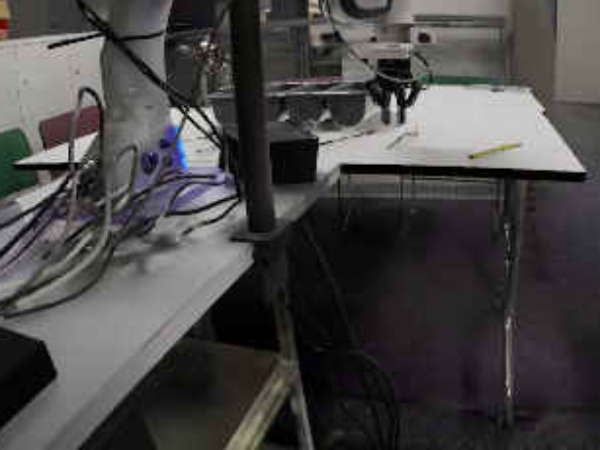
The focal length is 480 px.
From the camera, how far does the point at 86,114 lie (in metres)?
2.214

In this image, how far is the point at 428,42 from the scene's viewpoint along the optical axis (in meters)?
0.958

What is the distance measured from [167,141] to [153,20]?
0.191 metres

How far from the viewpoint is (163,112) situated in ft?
2.506

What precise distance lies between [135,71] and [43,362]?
1.692 ft

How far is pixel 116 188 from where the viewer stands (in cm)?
69.4

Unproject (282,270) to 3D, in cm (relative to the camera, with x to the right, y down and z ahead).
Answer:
(-2.3, 5.8, 61.5)

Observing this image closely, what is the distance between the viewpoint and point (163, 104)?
0.762 m

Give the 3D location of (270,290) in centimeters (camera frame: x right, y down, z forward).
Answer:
(-3.6, 7.9, 58.3)

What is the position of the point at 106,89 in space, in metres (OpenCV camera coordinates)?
(-0.320, -0.213, 0.726)

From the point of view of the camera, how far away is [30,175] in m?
1.941

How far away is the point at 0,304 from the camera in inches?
16.93

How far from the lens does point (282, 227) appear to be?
0.574 meters

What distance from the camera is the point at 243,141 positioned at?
530 millimetres
